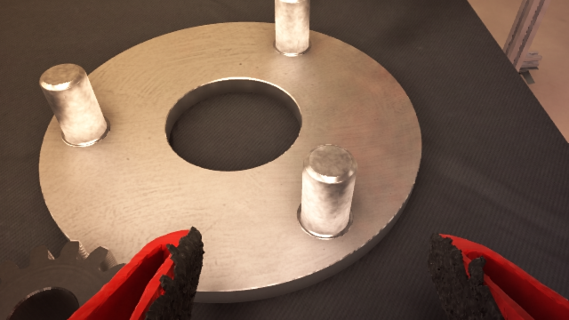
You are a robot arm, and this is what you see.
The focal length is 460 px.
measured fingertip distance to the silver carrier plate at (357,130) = 76 mm.
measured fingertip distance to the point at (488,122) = 115 mm.
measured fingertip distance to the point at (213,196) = 55 mm.
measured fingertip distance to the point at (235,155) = 77 mm.
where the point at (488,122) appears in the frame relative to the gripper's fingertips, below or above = Above.
